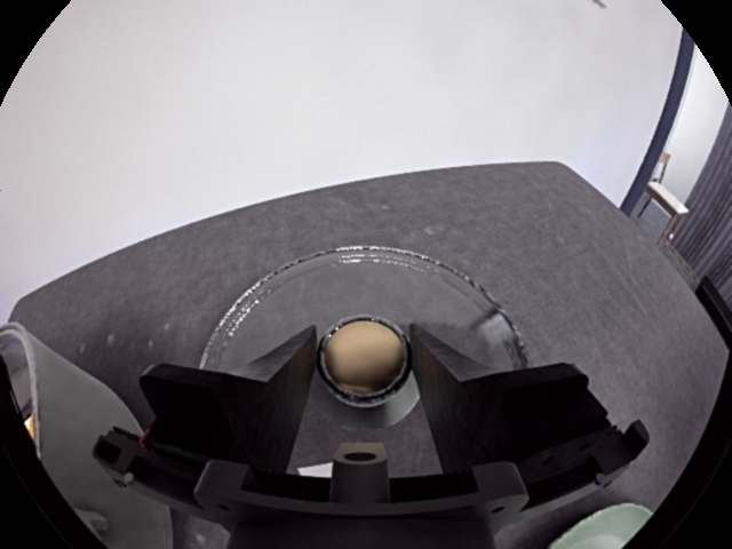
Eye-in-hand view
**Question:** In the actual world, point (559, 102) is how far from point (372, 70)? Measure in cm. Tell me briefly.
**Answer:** Looks like 43.4 centimeters.

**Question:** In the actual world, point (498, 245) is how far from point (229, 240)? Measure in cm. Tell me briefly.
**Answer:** Looks like 34.8 centimeters.

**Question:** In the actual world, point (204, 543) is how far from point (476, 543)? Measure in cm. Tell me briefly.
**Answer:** Looks like 23.4 centimeters.

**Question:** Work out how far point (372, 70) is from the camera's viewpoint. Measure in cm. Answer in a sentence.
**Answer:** The depth is 30.9 centimeters.

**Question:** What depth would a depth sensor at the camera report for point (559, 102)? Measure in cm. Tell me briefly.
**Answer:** 41.4 centimeters or so.

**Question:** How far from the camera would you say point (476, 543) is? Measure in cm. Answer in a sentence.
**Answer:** The camera is 2.7 centimeters from point (476, 543).

